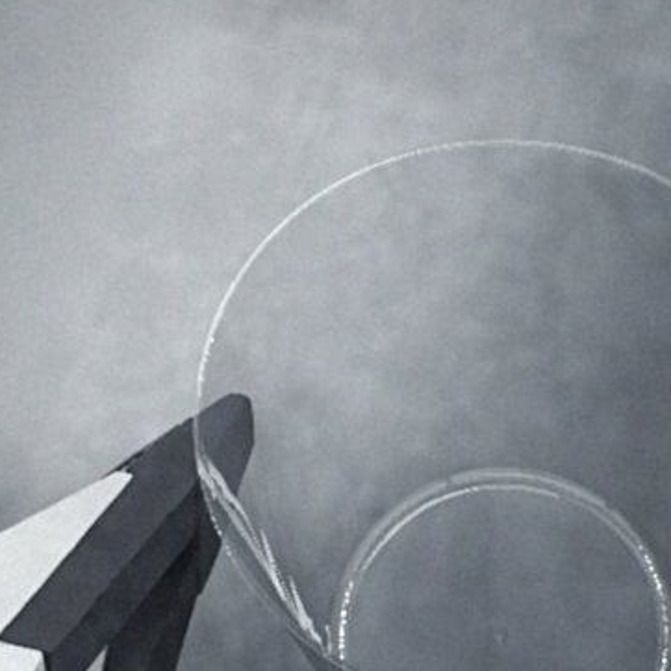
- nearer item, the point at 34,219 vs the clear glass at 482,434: The clear glass at 482,434.
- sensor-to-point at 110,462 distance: 30.8 cm.
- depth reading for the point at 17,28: 35.2 cm.
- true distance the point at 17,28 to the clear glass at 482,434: 13.4 cm.
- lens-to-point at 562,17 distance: 34.4 cm.
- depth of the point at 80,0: 35.4 cm.
